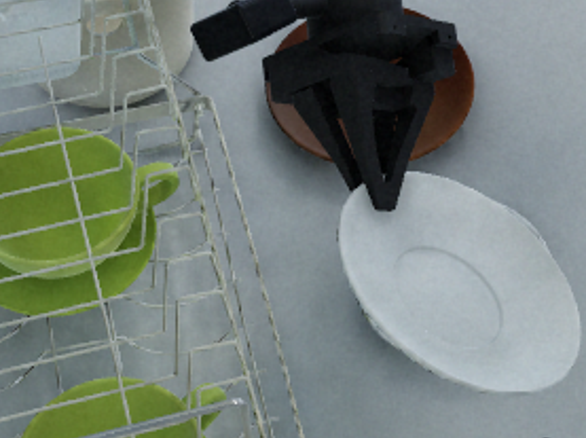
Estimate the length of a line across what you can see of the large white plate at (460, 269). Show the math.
Physical size ≈ 15.7 cm
Edge pixels: (359, 185), (557, 382)
Size in the image = sqrt((557 - 359)^2 + (382 - 185)^2) = 279 px
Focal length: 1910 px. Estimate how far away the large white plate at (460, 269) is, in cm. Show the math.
Depth = focal length * physical size / size in the image = 1910 * 15.7 / 279 = 107.5 cm
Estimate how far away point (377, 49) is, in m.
1.109
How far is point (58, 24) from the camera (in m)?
1.179
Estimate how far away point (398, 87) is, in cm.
109.7
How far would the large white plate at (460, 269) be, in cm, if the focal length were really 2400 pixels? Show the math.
Depth = focal length * physical size / size in the image = 2400 * 15.7 / 279 = 135.1 cm
